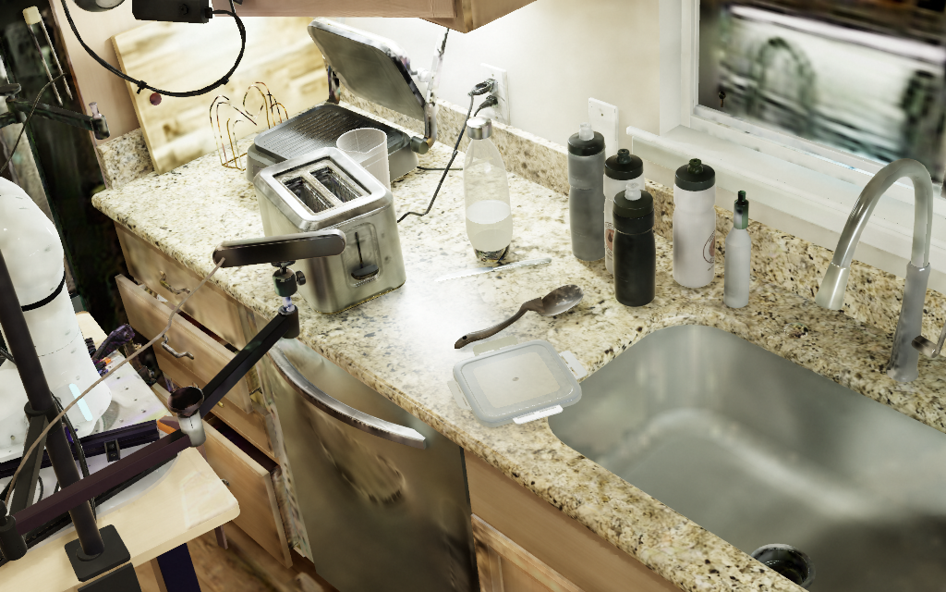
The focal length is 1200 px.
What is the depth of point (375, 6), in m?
1.967
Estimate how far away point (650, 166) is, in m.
2.230
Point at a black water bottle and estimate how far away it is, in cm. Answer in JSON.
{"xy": [636, 263], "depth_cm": 203.2}
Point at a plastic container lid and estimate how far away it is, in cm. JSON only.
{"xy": [533, 362], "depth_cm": 197.6}
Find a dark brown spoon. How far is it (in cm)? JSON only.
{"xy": [569, 293], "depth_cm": 212.0}
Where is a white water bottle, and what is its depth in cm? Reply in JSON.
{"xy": [688, 272], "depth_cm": 209.8}
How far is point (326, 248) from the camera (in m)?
1.574
